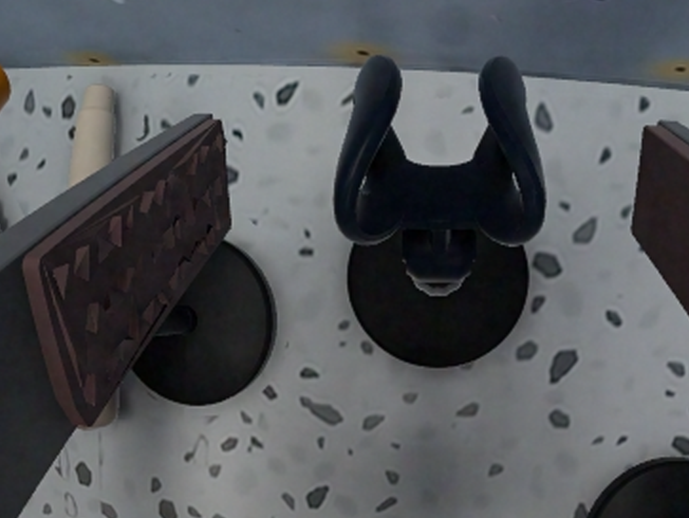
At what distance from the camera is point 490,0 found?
0.302 metres

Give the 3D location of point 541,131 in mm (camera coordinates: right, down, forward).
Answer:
(129, -83, 387)

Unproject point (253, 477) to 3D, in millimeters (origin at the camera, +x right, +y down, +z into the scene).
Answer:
(-64, 146, 401)

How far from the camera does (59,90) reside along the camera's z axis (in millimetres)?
440

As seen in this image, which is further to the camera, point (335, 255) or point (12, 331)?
point (335, 255)

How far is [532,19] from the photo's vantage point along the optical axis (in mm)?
317

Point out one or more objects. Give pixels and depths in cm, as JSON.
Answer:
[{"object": "black stand", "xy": [435, 274], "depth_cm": 14.4}]

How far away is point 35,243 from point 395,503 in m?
0.374

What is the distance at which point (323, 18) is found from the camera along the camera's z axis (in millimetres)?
344

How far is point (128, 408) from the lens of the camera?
416 mm

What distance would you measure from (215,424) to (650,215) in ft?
1.199

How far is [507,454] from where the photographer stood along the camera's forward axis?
14.88 inches

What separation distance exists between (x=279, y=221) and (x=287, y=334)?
0.074 meters

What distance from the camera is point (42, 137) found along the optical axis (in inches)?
17.30

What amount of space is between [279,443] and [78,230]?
1.189 feet

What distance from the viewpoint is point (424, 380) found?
0.388 metres
